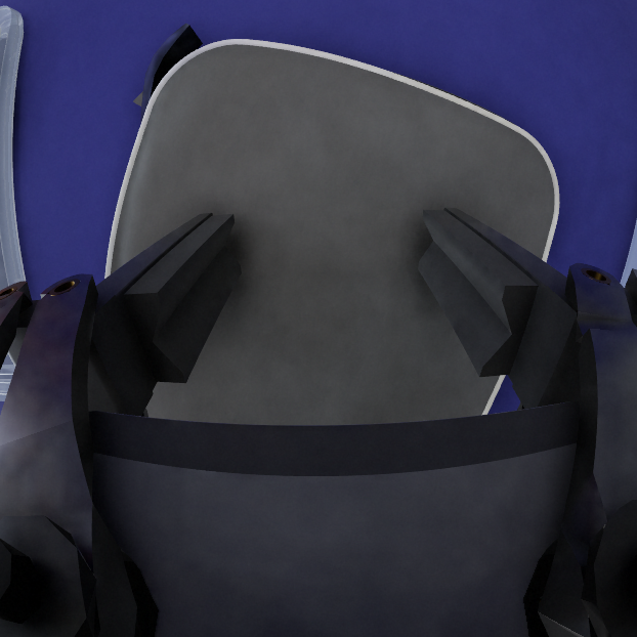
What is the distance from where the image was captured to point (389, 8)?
10.8 centimetres

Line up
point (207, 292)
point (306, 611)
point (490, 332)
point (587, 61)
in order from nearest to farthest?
point (306, 611), point (490, 332), point (207, 292), point (587, 61)

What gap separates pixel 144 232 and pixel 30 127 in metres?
0.141

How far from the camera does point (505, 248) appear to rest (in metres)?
0.065

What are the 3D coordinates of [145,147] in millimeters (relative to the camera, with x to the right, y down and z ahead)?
(-65, -64, 102)

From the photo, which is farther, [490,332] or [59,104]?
[59,104]

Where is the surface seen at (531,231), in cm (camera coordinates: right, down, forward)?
(8.9, -3.6, 11.5)

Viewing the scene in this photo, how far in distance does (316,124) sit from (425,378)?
0.107 meters

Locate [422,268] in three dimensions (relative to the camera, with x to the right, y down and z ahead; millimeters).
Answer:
(34, -16, 104)

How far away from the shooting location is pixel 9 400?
2.1 centimetres

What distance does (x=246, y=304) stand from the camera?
12.0cm

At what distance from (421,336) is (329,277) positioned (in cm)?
4.3

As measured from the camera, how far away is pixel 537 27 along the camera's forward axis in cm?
10.2

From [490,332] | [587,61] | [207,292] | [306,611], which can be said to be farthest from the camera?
[587,61]

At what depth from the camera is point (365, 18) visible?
0.110 metres

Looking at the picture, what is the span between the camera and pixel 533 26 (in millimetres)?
102

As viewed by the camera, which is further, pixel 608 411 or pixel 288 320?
pixel 288 320

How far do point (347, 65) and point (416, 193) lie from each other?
54 millimetres

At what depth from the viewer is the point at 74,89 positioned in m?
0.119

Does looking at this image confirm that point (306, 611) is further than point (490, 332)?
No

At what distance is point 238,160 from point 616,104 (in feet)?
0.725

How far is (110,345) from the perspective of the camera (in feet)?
0.159

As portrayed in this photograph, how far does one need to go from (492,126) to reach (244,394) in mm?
145
